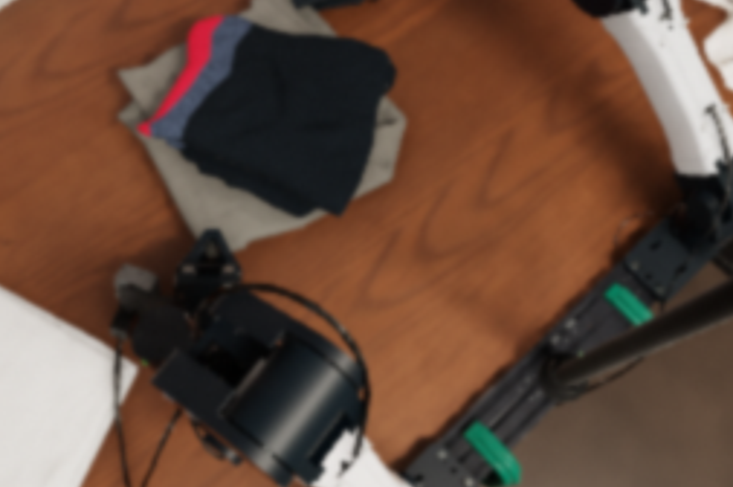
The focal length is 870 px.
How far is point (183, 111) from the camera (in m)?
0.946
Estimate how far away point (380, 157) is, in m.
1.027
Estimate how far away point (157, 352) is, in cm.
77.5
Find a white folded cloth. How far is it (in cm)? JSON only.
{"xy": [21, 395], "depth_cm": 90.7}
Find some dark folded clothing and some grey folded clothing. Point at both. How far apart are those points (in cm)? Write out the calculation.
Dark folded clothing: at (270, 94), depth ~ 95.6 cm
Grey folded clothing: at (224, 204), depth ~ 97.0 cm
Offset across the image ~ 13.2 cm
Depth offset = 97.0 - 95.6 = 1.4 cm
Straight-line distance = sqrt(offset across the image**2 + depth offset**2) = sqrt(13.2**2 + 1.4**2) = 13.3 cm
